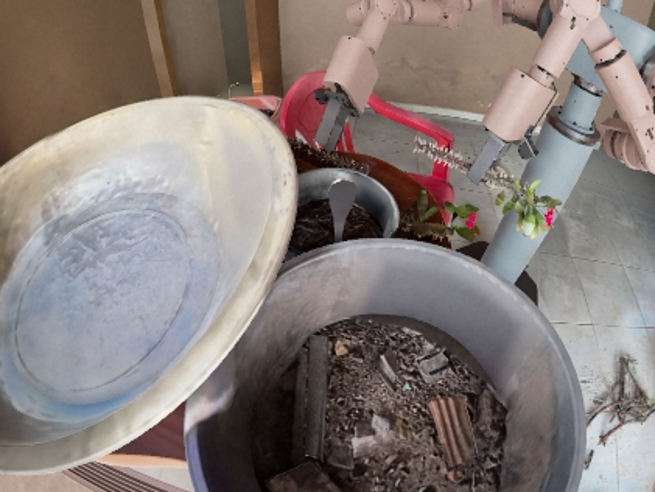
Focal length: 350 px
Check whether the distance from the camera to the thorny branch seen at x=526, y=221 is below 70 cm.
A: No B: Yes
=> B
Which has the lower depth value, the large round basin seen at x=27, y=312 or the spoon seen at x=341, y=204?
A: the spoon B: the large round basin
=> A
Judge whether point x=316, y=195 lies more than 100 cm away from the camera.
A: No B: Yes
=> A
Estimate the true distance between the large round basin seen at x=27, y=312 and the thorny branch seen at x=526, y=221.
A: 167.6 cm B: 76.9 cm
=> B
Tell me which of point x=315, y=298 and point x=271, y=3 sits nearer to the lens.
A: point x=271, y=3 B: point x=315, y=298
=> B
Work out how far point x=375, y=390 is from the camera's viewpoint.
A: 29.2 cm B: 59.2 cm C: 7.1 cm D: 14.4 cm
=> A
From the camera's point of view, is point x=61, y=232 more than 75 cm away?
A: No B: Yes
=> A
Tell me which of point x=347, y=358 and point x=143, y=87 is more distant from the lens.
A: point x=143, y=87 B: point x=347, y=358
=> A
